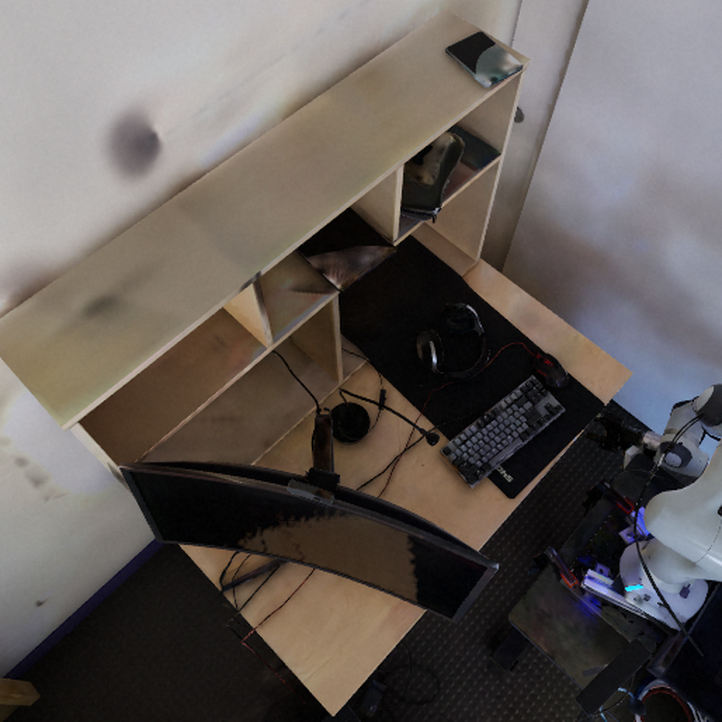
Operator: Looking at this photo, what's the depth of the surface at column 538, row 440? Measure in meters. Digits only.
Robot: 1.96
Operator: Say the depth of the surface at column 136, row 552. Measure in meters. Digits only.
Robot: 2.46
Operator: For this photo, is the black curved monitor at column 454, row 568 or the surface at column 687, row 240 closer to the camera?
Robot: black curved monitor at column 454, row 568
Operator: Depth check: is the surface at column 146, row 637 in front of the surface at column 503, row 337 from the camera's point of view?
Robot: no
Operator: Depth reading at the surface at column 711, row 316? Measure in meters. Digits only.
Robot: 2.15
